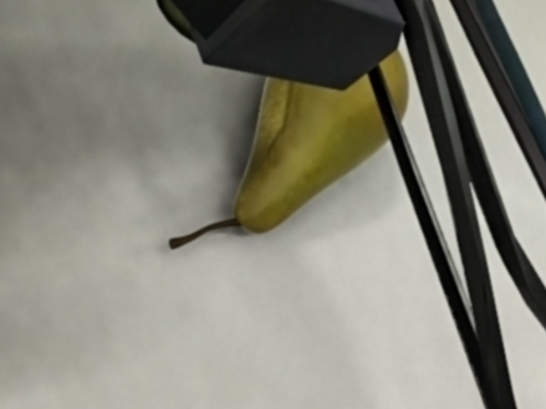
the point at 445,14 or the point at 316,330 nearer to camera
In this photo, of the point at 445,14 and the point at 316,330, the one closer to the camera is the point at 316,330.
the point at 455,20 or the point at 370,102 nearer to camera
In this photo, of the point at 455,20 and the point at 370,102, the one closer to the camera is the point at 370,102.
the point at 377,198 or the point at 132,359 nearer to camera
In this photo, of the point at 377,198 and the point at 132,359, the one closer to the camera is the point at 132,359.
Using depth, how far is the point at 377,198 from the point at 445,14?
The actual distance between the point at 377,198 and the point at 445,14 is close to 15.8 cm.
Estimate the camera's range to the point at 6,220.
From the viewpoint of this photo, the point at 6,220 is 26.9 cm away.
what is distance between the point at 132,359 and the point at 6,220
A string stretched from the point at 132,359 to the point at 6,220 would measure 7.2 cm.
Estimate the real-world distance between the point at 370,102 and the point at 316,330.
The actual distance between the point at 370,102 and the point at 316,330 is close to 10.1 cm.
